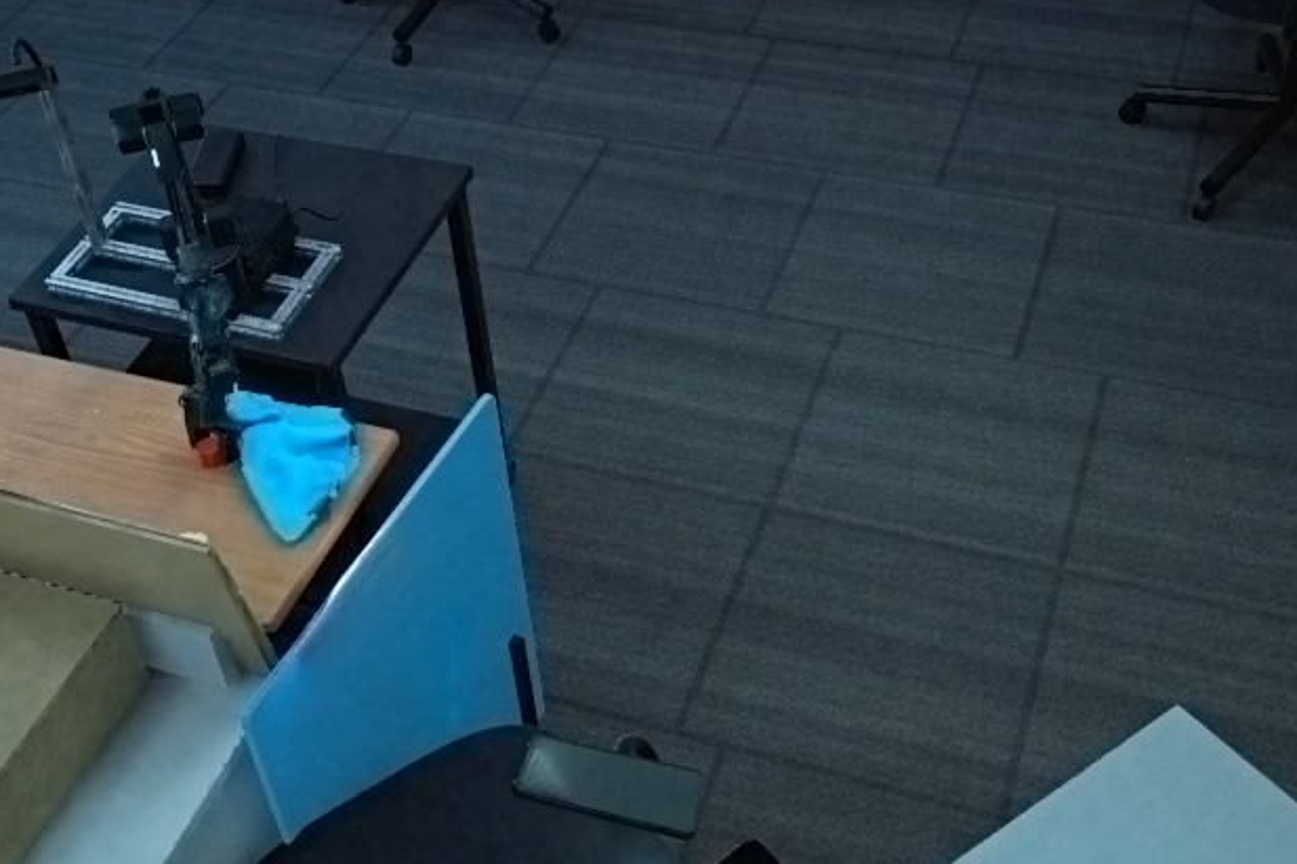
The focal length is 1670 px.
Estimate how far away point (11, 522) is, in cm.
191.6
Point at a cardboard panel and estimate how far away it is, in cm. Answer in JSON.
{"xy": [196, 581], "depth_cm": 185.9}
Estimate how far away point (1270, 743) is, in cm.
249.5
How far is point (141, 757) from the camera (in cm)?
193.7
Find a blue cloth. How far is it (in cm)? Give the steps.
Location: (307, 455)
Edges: (241, 467), (355, 438)
Apparent span = sqrt((355 - 241)**2 + (467 - 438)**2) = 118 px
Actual span ~ 14.8 cm
Depth = focal length * actual span / apparent span = 1670 * 14.8 / 118 = 209.5 cm
